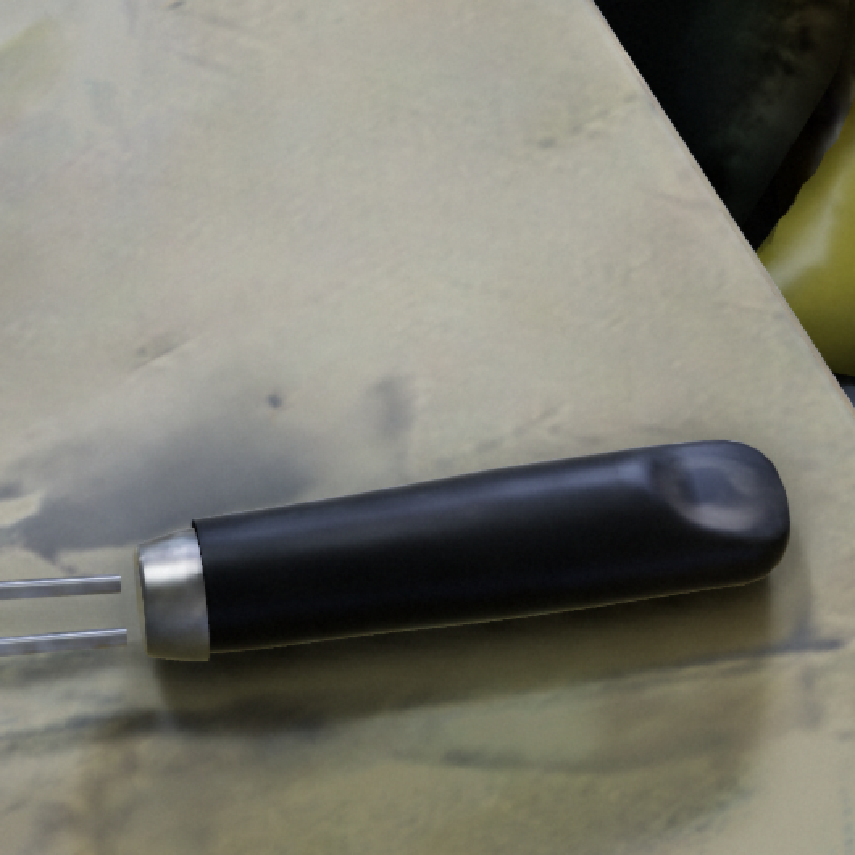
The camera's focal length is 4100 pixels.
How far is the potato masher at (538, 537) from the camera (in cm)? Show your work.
Physical span: about 13.0 cm
Edges: (135, 595), (788, 502)
Span in the image = sqrt((788 - 135)^2 + (595 - 502)^2) = 660 px
Distance = focal length * physical span / span in the image = 4100 * 13.0 / 660 = 80.8 cm
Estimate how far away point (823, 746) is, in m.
0.815
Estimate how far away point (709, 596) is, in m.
0.824
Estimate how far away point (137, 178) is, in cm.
84.9
